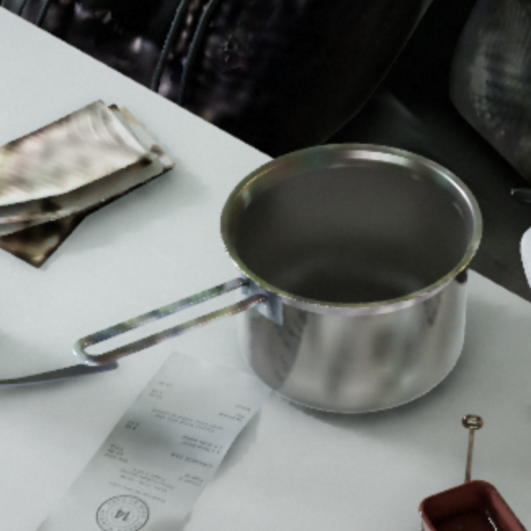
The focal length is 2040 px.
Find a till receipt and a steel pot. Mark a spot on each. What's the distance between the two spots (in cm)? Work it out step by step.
Till receipt: pixel (190, 446), depth ~ 131.5 cm
Steel pot: pixel (368, 306), depth ~ 127.2 cm
Difference across the image ~ 14.9 cm
Depth difference = 131.5 - 127.2 = 4.3 cm
Distance = sqrt(difference across the image**2 + depth difference**2) = sqrt(14.9**2 + 4.3**2) = 15.5 cm
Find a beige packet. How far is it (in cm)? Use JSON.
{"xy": [139, 177], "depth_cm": 152.8}
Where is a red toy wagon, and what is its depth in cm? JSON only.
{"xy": [448, 510], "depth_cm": 122.2}
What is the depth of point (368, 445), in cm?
132.1
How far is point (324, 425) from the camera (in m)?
1.336
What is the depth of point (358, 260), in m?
1.458
